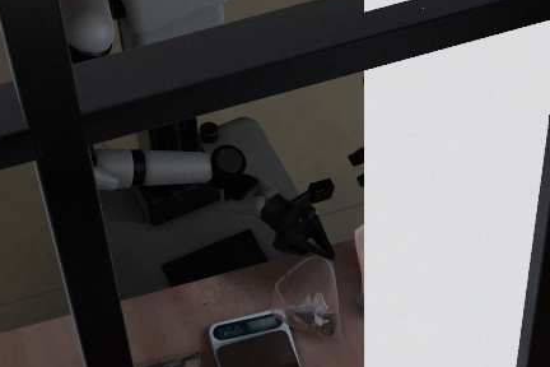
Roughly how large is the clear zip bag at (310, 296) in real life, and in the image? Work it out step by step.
True size ≈ 13.2 cm
Edges: (304, 331), (319, 256)
Apparent size = √((319 - 304)² + (331 - 256)²) = 76 px
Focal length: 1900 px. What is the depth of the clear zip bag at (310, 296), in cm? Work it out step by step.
Distance from the camera = focal length × true size / apparent size = 1900 × 13.2 / 76 = 330.0 cm
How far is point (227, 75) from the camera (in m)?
1.673
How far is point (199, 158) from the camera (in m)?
3.289
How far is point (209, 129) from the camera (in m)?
3.993
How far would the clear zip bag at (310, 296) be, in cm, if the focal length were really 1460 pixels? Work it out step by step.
Distance from the camera = focal length × true size / apparent size = 1460 × 13.2 / 76 = 253.6 cm
